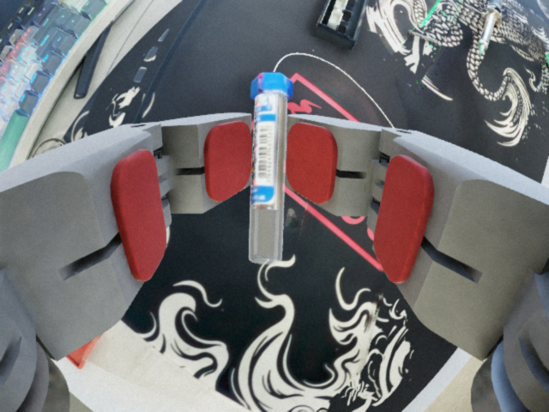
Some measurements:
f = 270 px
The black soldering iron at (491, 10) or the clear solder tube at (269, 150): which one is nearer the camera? The clear solder tube
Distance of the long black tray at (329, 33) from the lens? ~0.166 m
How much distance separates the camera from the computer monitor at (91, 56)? ~0.163 m
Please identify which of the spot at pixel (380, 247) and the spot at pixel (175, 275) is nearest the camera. The spot at pixel (380, 247)
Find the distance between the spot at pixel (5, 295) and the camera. ~0.024 m
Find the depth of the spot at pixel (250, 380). ~0.178 m
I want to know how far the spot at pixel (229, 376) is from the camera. ~0.177 m
